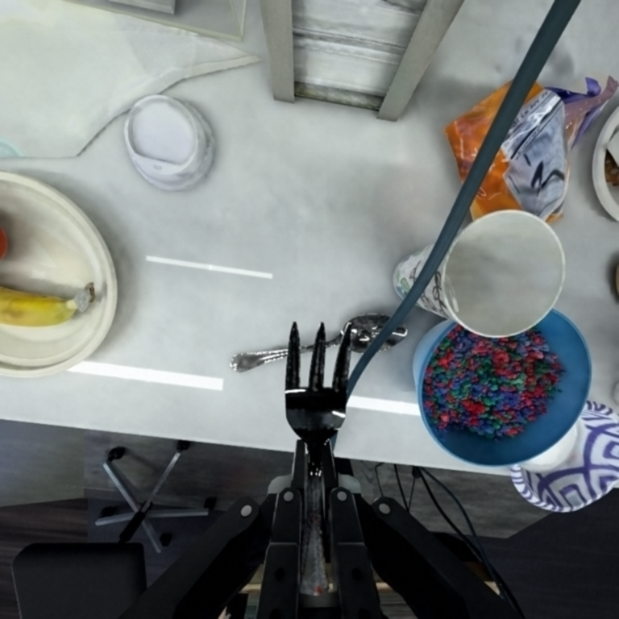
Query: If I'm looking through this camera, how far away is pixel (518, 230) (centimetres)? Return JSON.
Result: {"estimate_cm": 15.4}
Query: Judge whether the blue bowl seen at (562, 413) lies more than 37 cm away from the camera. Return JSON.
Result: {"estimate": false}
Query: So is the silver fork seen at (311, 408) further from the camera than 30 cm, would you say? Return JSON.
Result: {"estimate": false}
